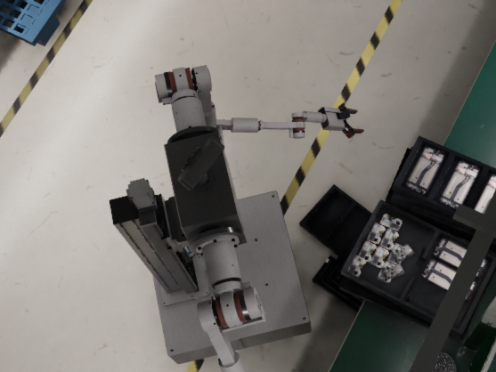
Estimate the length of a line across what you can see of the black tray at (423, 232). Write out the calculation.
Actual span: about 29.2 cm
Opposite edges: (385, 297), (425, 221)
Span in the image = sqrt((425 - 385)^2 + (297 - 221)^2) = 86 px
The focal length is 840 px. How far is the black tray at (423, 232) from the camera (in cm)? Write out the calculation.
Depth = focal length * actual span / span in the image = 840 * 29.2 / 86 = 285.2 cm
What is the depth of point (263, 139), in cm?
391.4
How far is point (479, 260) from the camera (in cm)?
179.5
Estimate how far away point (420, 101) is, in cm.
388.9
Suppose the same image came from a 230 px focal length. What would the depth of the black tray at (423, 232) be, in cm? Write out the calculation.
Depth = focal length * actual span / span in the image = 230 * 29.2 / 86 = 78.1 cm
